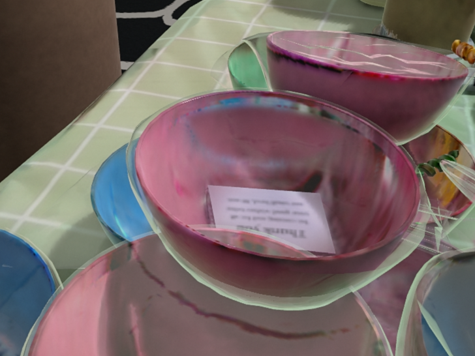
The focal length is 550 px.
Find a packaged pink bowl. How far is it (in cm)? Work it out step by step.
Pixel: (325, 188)
Edges: (126, 165), (426, 224)
Size in the image = √((426 - 126)² + (224 - 165)²) = 306 px
Physical size ≈ 7.8 cm
Distance = focal length · physical size / size in the image = 550 · 7.8 / 306 = 14.0 cm
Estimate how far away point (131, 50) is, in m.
1.258
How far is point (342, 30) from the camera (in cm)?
41.5
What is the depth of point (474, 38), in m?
0.408
